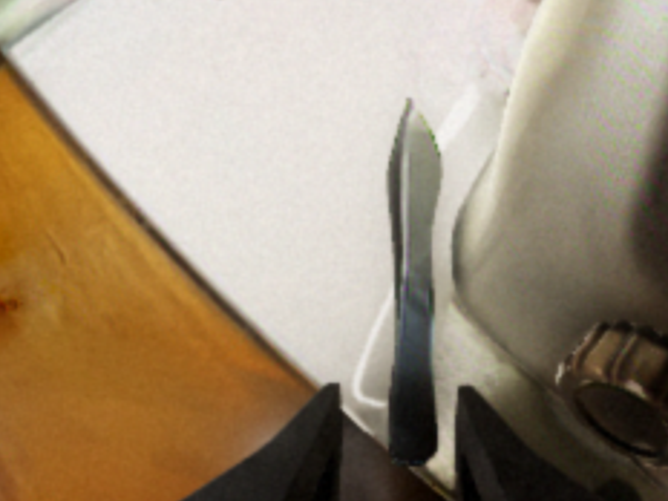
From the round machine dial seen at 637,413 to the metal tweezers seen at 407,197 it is 84 millimetres.
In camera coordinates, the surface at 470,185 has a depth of 153 millimetres.
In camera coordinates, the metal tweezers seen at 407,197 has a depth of 145 millimetres.
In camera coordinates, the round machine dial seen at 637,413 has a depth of 80 millimetres.
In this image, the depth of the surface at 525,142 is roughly 89 millimetres.
